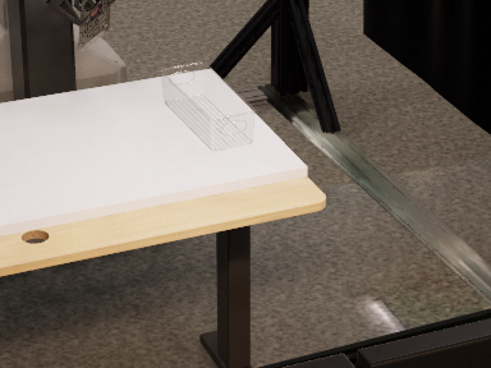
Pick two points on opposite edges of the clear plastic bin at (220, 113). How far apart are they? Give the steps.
Physical size ≈ 11.9 cm
Opposite edges: (186, 125), (228, 84)
Size in pixels = √((228 - 186)² + (125 - 84)²) = 59 px
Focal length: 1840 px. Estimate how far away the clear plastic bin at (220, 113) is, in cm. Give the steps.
Distance from the camera = focal length · physical size / size in pixels = 1840 · 11.9 / 59 = 371.1 cm
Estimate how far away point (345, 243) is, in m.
4.434
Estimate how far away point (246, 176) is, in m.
3.502
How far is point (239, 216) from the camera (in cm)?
341.1
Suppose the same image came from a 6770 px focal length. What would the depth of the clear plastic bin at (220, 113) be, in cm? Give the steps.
Distance from the camera = focal length · physical size / size in pixels = 6770 · 11.9 / 59 = 1365.5 cm
